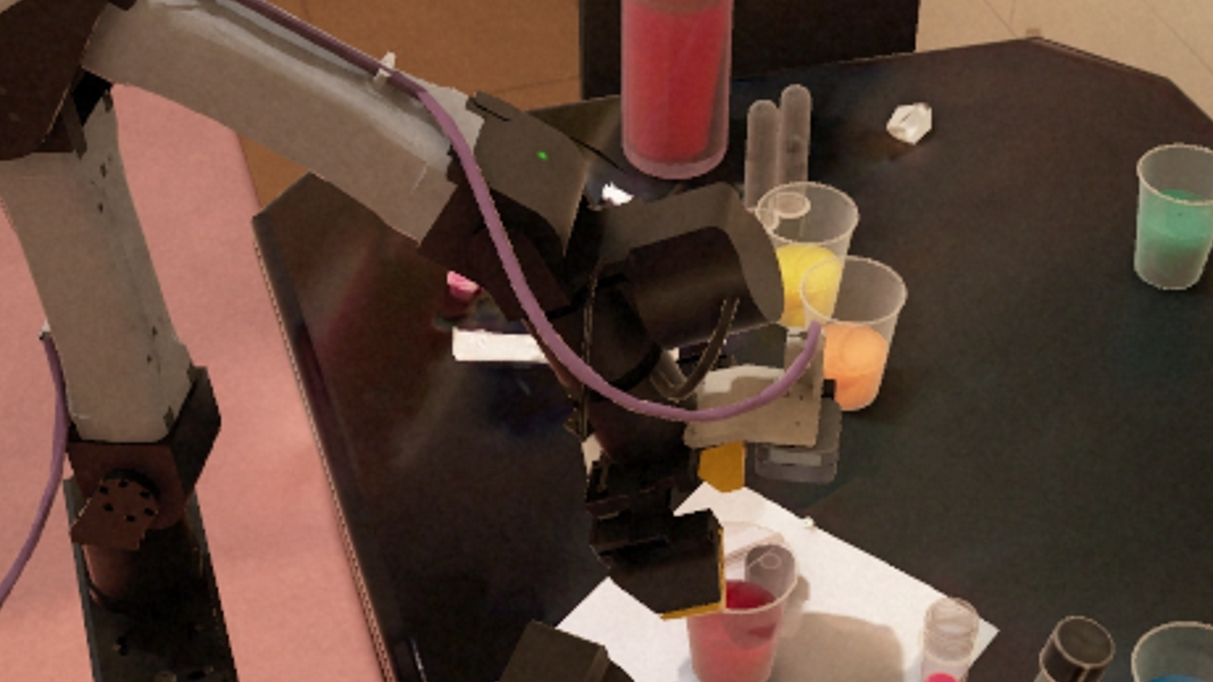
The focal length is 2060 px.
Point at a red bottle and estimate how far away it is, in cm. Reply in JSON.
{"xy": [669, 90], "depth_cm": 151.2}
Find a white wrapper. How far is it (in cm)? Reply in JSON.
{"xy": [482, 348], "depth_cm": 141.8}
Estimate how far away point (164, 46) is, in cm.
94.2
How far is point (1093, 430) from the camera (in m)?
1.361
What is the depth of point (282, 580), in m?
1.622
